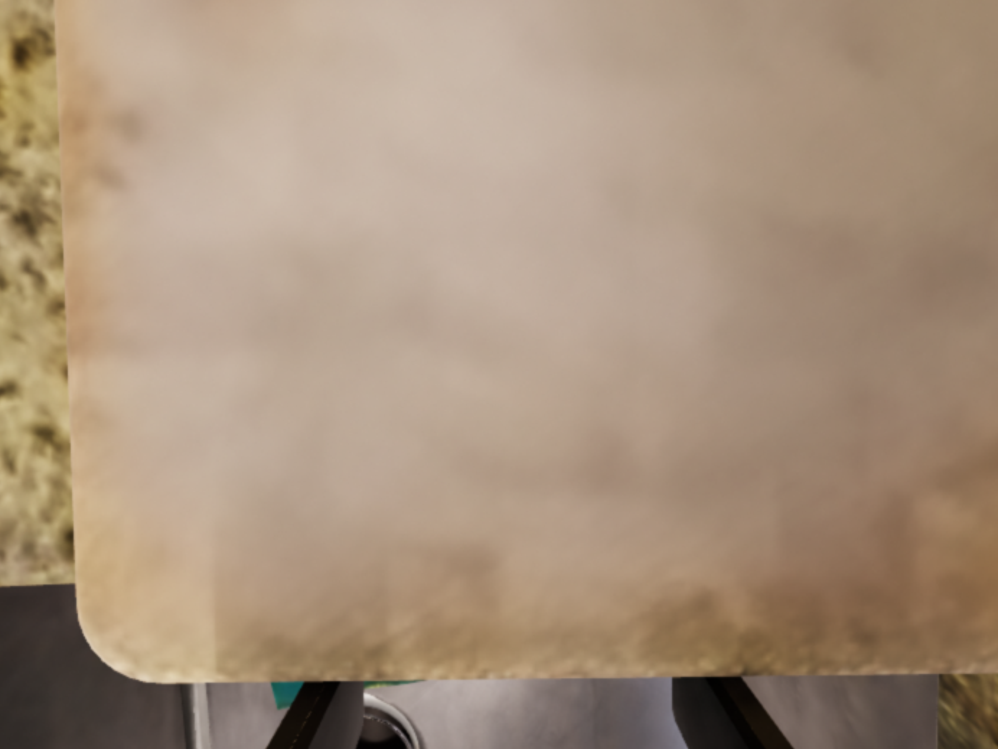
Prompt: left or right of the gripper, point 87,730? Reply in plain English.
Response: Going by the photo, left.

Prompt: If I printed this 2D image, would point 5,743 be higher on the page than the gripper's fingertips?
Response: No.

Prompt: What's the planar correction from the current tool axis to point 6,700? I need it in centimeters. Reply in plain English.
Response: Move the gripper 24.6 centimetres left and 9.3 centimetres down.

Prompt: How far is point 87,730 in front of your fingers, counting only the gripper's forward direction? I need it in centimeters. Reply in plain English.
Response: Close to 10.3 centimetres.

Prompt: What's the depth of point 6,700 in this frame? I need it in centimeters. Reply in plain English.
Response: Depth: 16.6 centimetres.

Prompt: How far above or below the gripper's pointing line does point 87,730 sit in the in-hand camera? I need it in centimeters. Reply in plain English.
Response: Nudge it 14.0 centimetres down.

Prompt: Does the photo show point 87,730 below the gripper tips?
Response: Yes.

